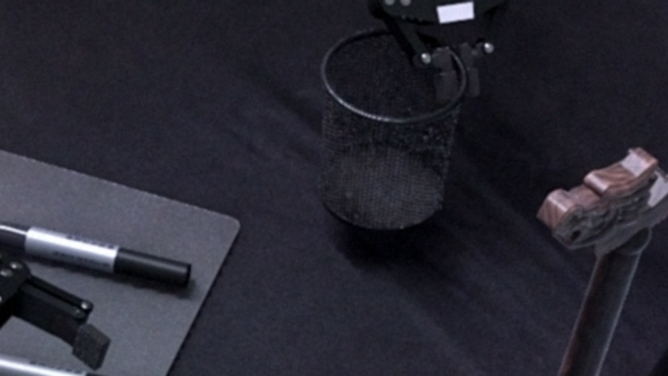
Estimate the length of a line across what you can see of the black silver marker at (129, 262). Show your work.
Physical size ≈ 10.7 cm
Endpoints: (26, 238), (189, 277)
Size in the image = √((189 − 26)² + (277 − 238)²) = 168 px
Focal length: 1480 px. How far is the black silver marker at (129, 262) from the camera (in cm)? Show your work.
Depth = focal length × physical size ÷ size in the image = 1480 × 10.7 ÷ 168 = 94.3 cm
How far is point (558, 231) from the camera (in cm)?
47.3
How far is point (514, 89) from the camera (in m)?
1.077
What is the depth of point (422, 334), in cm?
91.9
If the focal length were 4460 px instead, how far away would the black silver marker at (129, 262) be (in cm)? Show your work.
Depth = focal length × physical size ÷ size in the image = 4460 × 10.7 ÷ 168 = 284.1 cm
